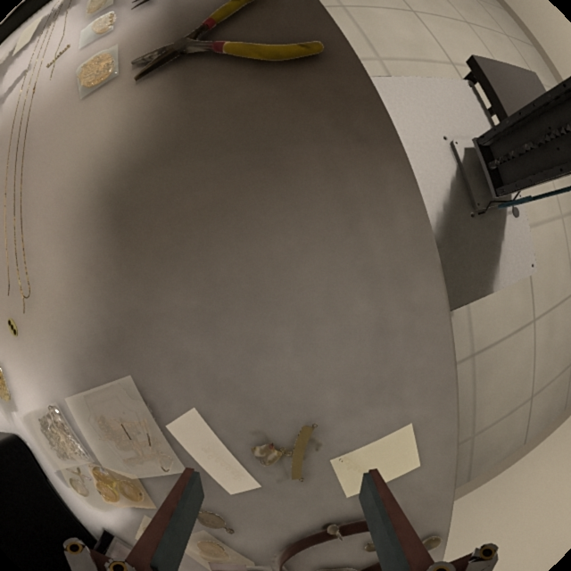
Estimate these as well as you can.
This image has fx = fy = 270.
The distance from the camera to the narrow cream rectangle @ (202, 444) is 129 mm.
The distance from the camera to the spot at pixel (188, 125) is 123 mm.
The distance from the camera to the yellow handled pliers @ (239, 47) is 112 mm.
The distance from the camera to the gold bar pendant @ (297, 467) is 131 mm.
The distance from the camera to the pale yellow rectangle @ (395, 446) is 131 mm.
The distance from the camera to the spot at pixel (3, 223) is 124 mm.
